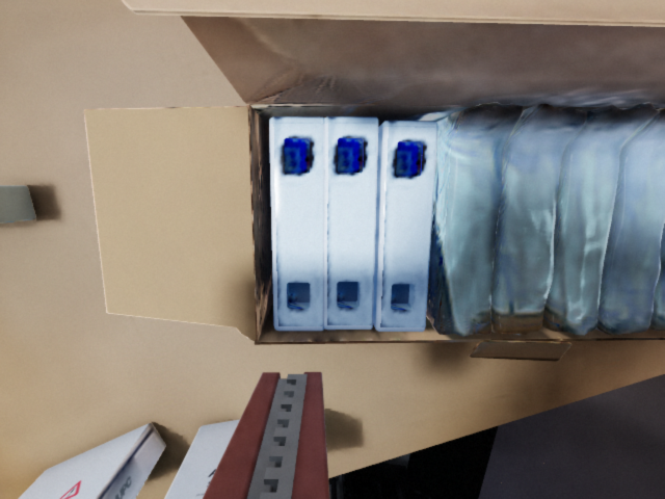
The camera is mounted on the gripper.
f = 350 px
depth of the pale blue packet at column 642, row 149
Approximately 13.5 centimetres.
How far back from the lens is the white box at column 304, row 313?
I'd say 14.4 centimetres.
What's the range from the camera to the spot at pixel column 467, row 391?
Roughly 25.2 centimetres from the viewpoint.
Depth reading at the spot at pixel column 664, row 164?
It's 13.7 centimetres away.
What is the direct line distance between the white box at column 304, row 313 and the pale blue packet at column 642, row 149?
Straight line: 14.6 centimetres.
